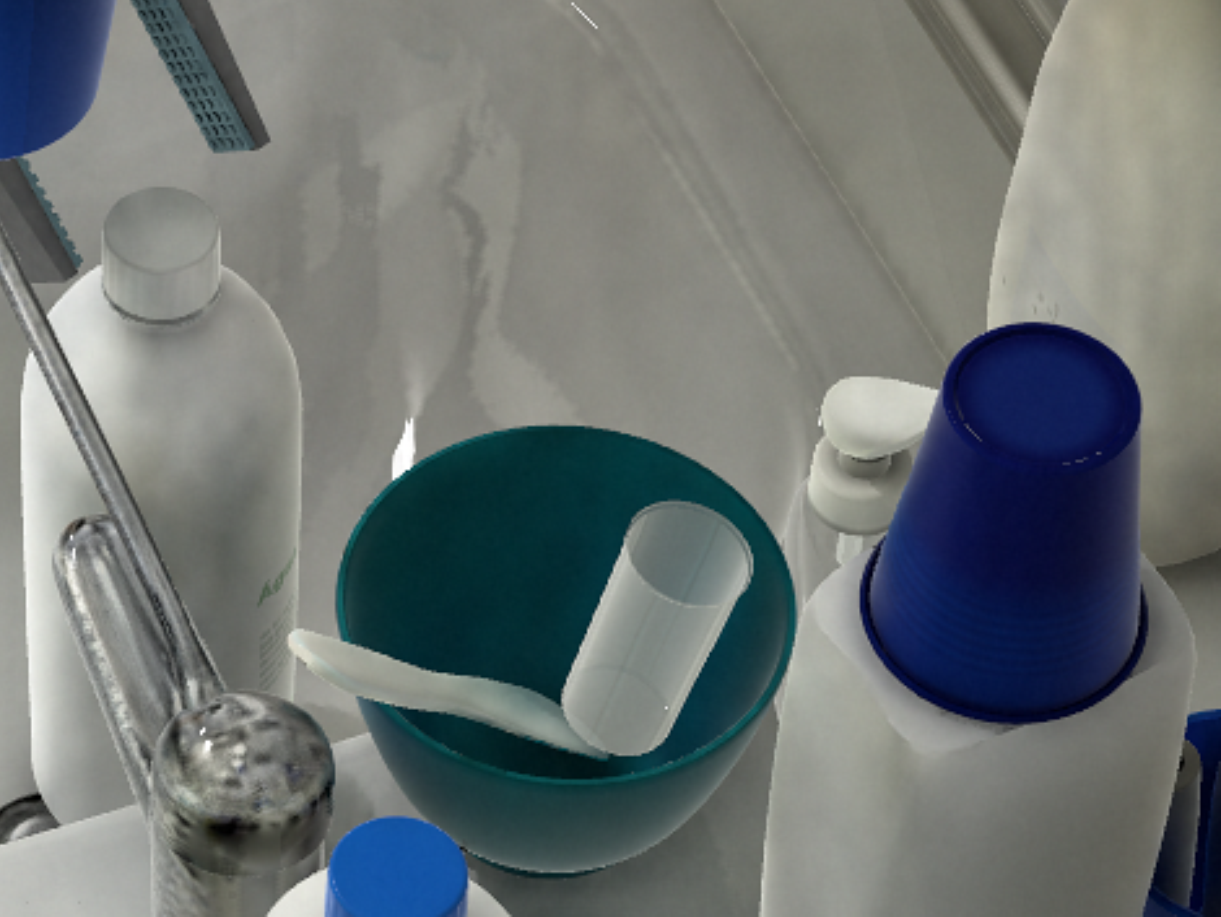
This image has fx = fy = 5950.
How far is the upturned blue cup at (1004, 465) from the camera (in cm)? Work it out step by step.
Actual span ≈ 10.1 cm
Edges: (1004, 324), (1004, 724)
Span in the image = 724 - 324 = 400 px
Depth = focal length * actual span / span in the image = 5950 * 10.1 / 400 = 150.2 cm
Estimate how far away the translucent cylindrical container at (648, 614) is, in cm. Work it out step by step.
Actual span ≈ 3.3 cm
Edges: (600, 601), (708, 655)
Span in the image = sqrt((708 - 600)^2 + (655 - 601)^2) = 121 px
Depth = focal length * actual span / span in the image = 5950 * 3.3 / 121 = 162.3 cm
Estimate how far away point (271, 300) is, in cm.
190.7
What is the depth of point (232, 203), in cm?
190.9
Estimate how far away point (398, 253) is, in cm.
190.3
